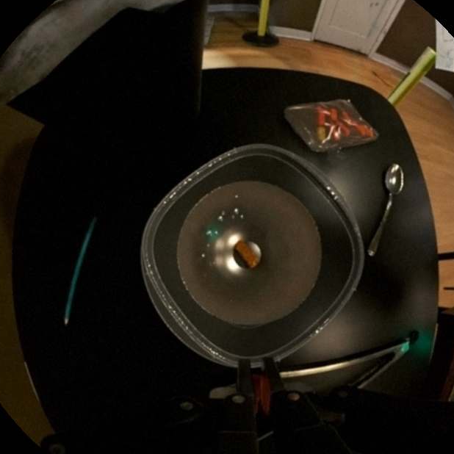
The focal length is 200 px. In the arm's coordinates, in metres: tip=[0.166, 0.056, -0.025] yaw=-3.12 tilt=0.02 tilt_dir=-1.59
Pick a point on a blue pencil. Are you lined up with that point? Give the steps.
Blue pencil: pixel (73, 284)
Spot straight below the gripper: (247, 332)
Gap right in the picture ≈ -0.235 m
Gap up in the picture ≈ 0.026 m
Picture right, in the arm's axes = (cos(yaw), sin(yaw)) = (cos(-3.12), sin(-3.12)) = (-1.000, -0.022)
Picture up, in the arm's axes = (-sin(yaw), cos(yaw)) = (0.022, -1.000)
Move = gap right · picture right + gap up · picture up = -0.235 · (-1.000, -0.022) + 0.026 · (0.022, -1.000) = (0.236, -0.021) m
Goal = tip + move = (0.166, 0.056) + (0.236, -0.021) = (0.402, 0.035) m
Length of the move = √(0.236² + (-0.021)²) = 0.237 m
Lined up (within 0.02 m)? 0.237 ≥ 0.02, so no
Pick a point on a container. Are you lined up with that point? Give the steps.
Container: pixel (292, 228)
Spot straight below the gripper: (247, 332)
Gap right in the picture ≈ 0.046 m
Gap up in the picture ≈ 0.100 m
Picture right, in the arm's axes = (cos(yaw), sin(yaw)) = (cos(-3.12), sin(-3.12)) = (-1.000, -0.022)
Picture up, in the arm's axes = (-sin(yaw), cos(yaw)) = (0.022, -1.000)
Move = gap right · picture right + gap up · picture up = 0.046 · (-1.000, -0.022) + 0.100 · (0.022, -1.000) = (-0.044, -0.101) m
Goal = tip + move = (0.166, 0.056) + (-0.044, -0.101) = (0.122, -0.045) m
Length of the move = √((-0.044)² + (-0.101)²) = 0.110 m
Lined up (within 0.02 m)? 0.110 ≥ 0.02, so no
